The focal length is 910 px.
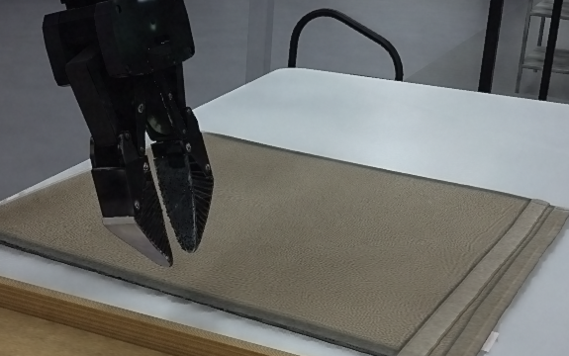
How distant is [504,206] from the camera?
800mm

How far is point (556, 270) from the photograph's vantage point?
2.251 ft

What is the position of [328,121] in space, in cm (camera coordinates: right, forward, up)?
(5.1, 105.7, 6.6)

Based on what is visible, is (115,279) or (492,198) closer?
(115,279)

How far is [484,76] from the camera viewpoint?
2.134m

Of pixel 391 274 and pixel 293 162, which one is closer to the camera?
pixel 391 274

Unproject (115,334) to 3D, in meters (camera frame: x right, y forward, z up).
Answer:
(-0.100, 0.538, -0.093)

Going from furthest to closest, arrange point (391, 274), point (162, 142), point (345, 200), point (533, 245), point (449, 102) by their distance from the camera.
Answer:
point (449, 102), point (345, 200), point (533, 245), point (391, 274), point (162, 142)

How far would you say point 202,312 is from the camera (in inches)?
23.36

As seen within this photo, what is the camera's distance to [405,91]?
1.220 m

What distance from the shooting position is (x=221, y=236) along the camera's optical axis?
0.703m

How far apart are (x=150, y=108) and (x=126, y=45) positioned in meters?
0.070

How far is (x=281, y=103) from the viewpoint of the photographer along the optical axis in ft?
3.689

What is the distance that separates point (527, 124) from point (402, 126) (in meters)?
0.162

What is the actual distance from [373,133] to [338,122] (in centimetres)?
5.3

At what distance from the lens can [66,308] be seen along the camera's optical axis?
0.548 meters

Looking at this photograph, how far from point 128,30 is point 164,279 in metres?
0.180
